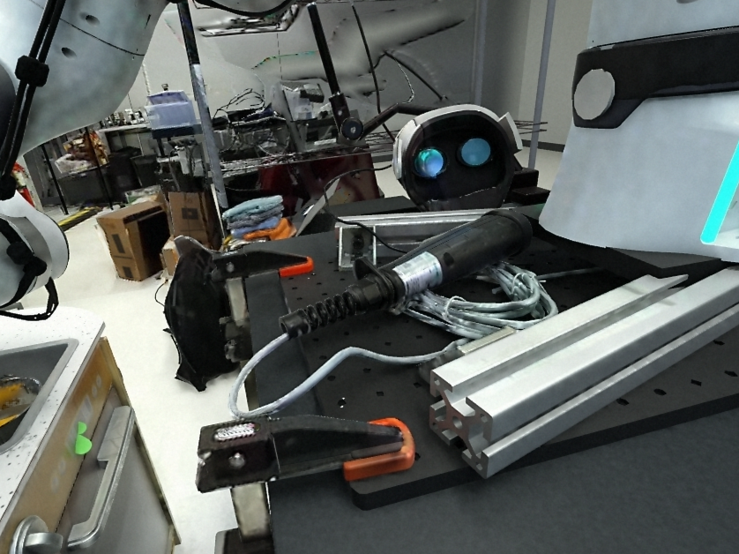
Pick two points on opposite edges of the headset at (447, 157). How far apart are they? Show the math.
Actual span ≈ 15.8 cm
Edges: (392, 161), (513, 154)
Span in pixels = √((513 - 392)² + (161 - 154)²) = 121 px
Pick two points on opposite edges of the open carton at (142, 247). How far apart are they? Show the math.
Actual span ≈ 44.8 cm
Edges: (128, 206), (151, 274)
Span in pixels = √((151 - 128)² + (274 - 206)²) = 72 px
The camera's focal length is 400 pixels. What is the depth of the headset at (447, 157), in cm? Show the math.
Depth = focal length × actual span / span in pixels = 400 × 15.8 / 121 = 52.2 cm
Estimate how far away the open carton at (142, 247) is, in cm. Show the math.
Depth = focal length × actual span / span in pixels = 400 × 44.8 / 72 = 248.9 cm
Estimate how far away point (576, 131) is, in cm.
32.3
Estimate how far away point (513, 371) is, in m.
0.215
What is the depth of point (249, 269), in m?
0.426
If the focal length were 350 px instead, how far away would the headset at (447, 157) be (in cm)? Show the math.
Depth = focal length × actual span / span in pixels = 350 × 15.8 / 121 = 45.7 cm
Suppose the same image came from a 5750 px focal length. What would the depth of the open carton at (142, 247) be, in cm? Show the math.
Depth = focal length × actual span / span in pixels = 5750 × 44.8 / 72 = 3577.8 cm
